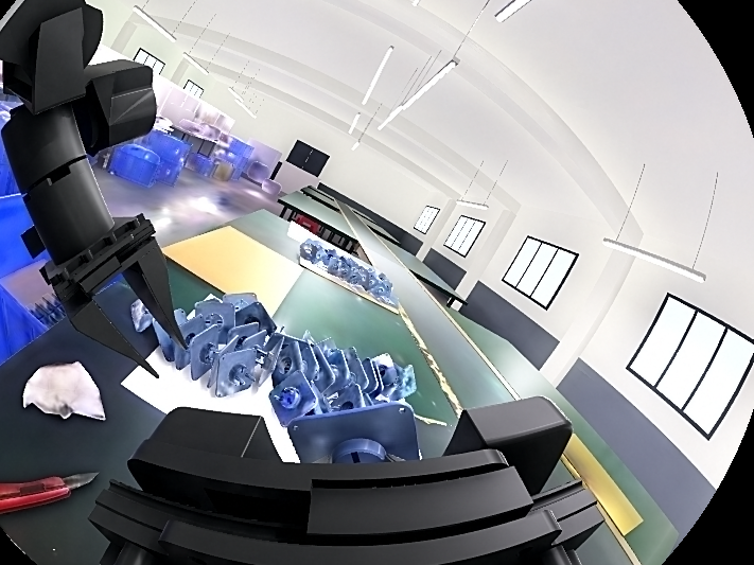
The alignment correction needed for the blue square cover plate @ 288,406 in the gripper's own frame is 3.3 inches to the left and 5.0 inches down.
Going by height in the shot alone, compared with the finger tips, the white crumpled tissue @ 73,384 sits higher.
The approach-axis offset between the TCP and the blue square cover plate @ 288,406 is 7.8 inches.
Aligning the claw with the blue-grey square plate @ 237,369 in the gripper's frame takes 5.8 inches to the left and 2.8 inches down.
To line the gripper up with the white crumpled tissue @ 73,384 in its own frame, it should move 11.8 inches to the left and 1.4 inches down.
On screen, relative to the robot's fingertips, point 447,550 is lower.
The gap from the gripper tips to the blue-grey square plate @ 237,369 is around 10.1 inches.
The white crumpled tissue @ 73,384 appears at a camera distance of 8.1 inches.
